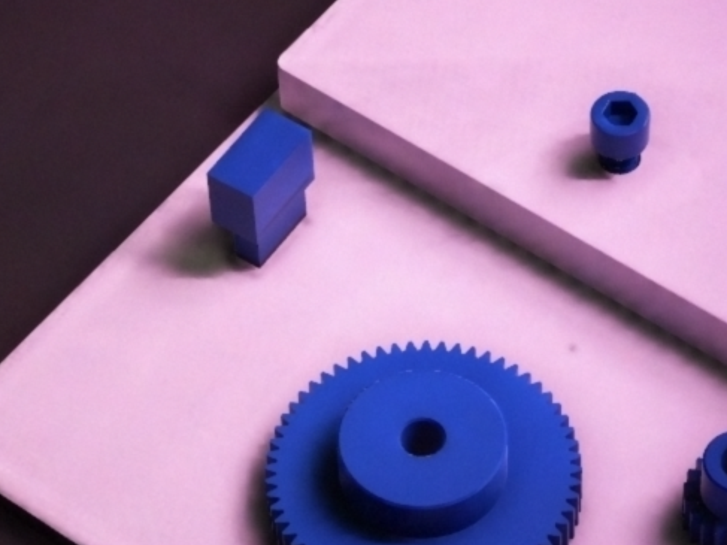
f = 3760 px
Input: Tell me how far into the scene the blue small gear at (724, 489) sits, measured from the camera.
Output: about 28.5 inches
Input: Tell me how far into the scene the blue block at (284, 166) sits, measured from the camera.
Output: about 30.4 inches
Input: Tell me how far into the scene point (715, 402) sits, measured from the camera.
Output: about 30.0 inches
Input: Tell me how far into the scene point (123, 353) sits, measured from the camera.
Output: about 30.5 inches
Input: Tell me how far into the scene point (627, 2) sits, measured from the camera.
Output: about 31.9 inches
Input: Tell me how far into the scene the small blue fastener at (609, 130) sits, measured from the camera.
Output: about 30.3 inches
